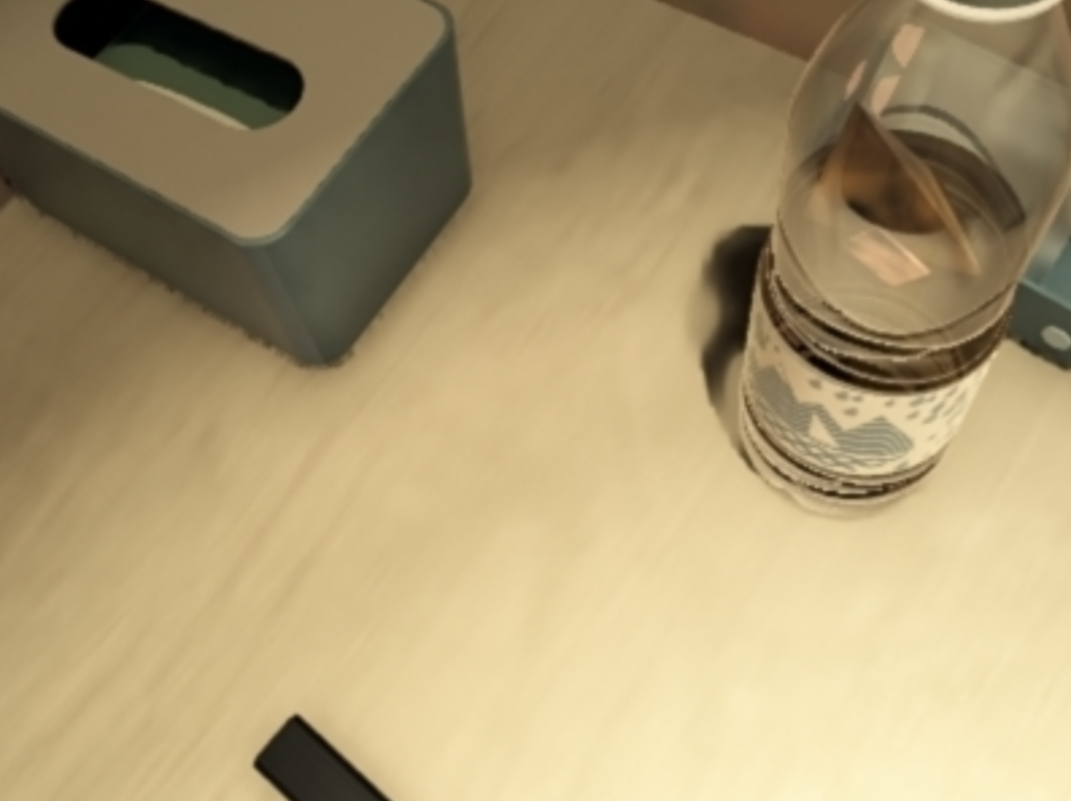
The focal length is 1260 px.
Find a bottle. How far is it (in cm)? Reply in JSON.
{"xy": [848, 392], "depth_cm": 31.7}
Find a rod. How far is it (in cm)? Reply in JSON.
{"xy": [292, 764], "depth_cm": 36.0}
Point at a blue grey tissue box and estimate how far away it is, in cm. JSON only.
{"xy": [376, 246], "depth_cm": 41.8}
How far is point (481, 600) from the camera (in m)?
0.393
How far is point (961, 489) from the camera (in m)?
0.393
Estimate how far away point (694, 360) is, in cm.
42.7
